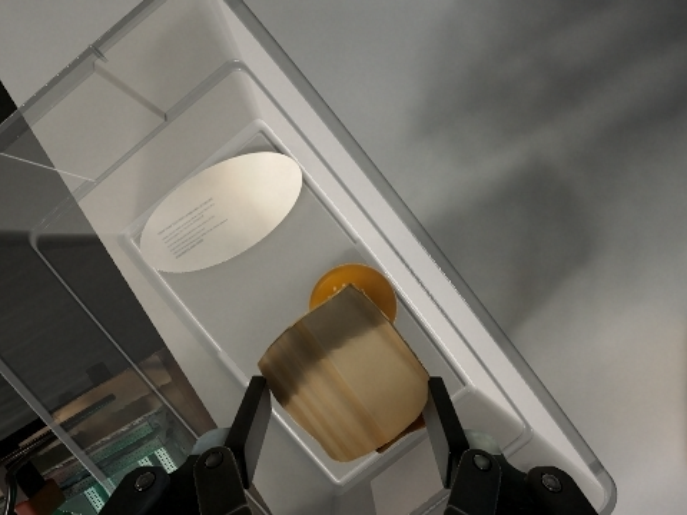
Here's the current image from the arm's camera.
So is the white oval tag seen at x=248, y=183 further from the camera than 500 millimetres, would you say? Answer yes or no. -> No
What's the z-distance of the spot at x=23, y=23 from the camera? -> 249 millimetres
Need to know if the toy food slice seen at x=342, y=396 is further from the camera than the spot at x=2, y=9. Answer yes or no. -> No
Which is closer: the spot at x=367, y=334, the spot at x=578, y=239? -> The spot at x=367, y=334
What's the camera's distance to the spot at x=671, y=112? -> 253 millimetres
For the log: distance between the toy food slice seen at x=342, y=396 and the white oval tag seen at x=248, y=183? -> 180 millimetres
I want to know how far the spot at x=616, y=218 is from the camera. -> 260 millimetres
